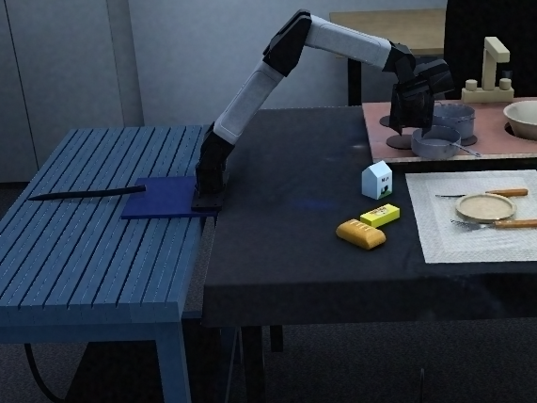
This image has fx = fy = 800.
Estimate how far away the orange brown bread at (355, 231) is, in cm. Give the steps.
True size ≈ 9.6 cm
Edges: (339, 225), (381, 243)
Size in the image = √((381 - 339)² + (243 - 225)²) = 46 px
Depth = focal length × true size / size in the image = 800 × 9.6 / 46 = 167.0 cm
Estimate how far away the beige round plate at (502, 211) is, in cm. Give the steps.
True size ≈ 13.0 cm
Edges: (455, 208), (517, 208)
Size in the image = 517 - 455 = 62 px
Depth = focal length × true size / size in the image = 800 × 13.0 / 62 = 167.7 cm
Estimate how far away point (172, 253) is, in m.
1.617
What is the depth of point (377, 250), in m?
1.583
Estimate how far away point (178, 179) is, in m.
1.930
